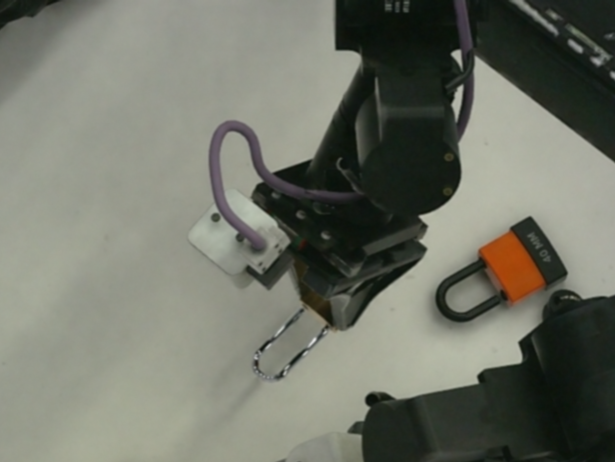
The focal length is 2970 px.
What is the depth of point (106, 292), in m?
1.919
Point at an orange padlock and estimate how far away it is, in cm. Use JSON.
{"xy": [534, 262], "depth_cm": 190.2}
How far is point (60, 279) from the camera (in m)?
1.922
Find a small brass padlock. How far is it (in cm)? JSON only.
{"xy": [309, 301], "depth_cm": 184.5}
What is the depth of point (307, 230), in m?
1.728
